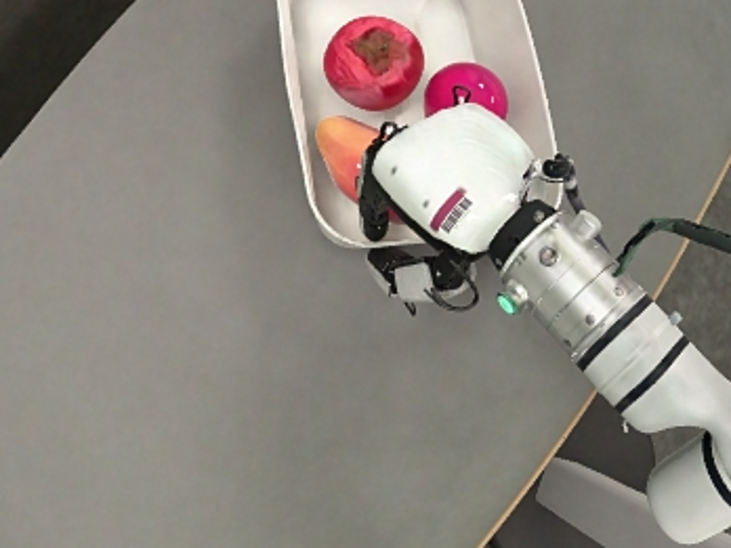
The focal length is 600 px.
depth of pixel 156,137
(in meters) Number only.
0.515

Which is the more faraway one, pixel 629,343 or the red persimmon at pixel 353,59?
red persimmon at pixel 353,59

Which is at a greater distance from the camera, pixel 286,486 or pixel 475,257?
pixel 286,486

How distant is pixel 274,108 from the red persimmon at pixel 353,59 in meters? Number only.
0.093

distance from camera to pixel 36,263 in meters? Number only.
0.488

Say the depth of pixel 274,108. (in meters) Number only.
0.536

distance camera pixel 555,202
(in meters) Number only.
0.477

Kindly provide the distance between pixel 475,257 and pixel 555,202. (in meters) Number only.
0.159

